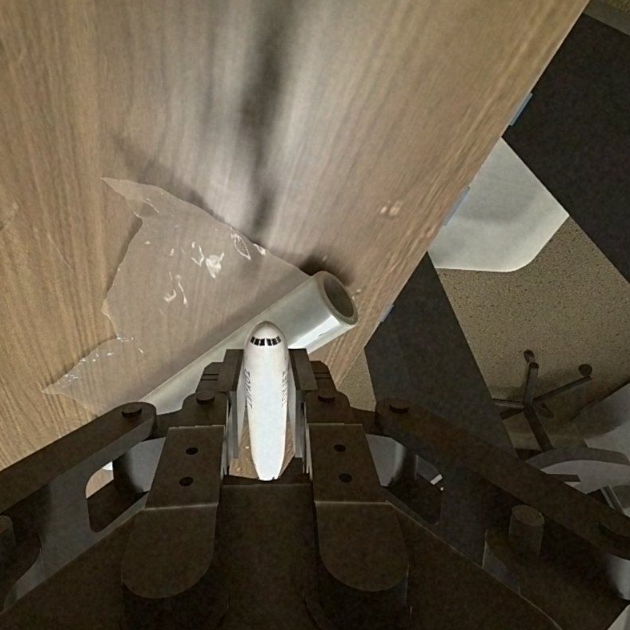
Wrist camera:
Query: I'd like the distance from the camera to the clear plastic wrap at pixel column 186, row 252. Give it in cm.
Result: 26.4 centimetres
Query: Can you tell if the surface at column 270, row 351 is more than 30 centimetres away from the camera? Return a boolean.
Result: false
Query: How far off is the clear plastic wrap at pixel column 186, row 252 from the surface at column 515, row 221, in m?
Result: 0.869 metres
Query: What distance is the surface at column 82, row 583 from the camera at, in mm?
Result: 62 millimetres
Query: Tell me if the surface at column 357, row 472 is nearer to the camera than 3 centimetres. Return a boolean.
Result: false
